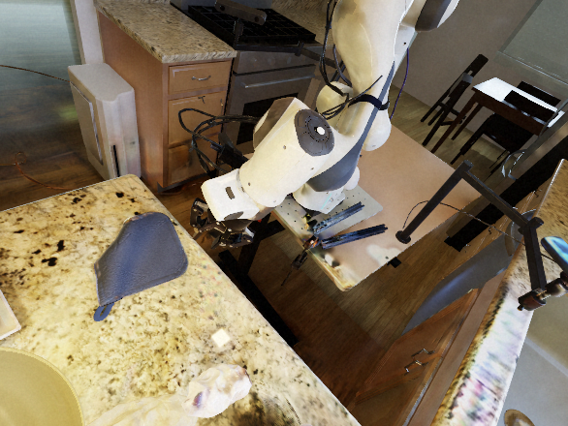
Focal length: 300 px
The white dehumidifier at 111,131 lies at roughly 1597 millimeters from the camera.
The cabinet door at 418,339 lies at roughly 1328 millimeters from the camera.
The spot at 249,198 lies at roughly 460 millimeters from the camera.
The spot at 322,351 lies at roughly 1557 millimeters from the camera.
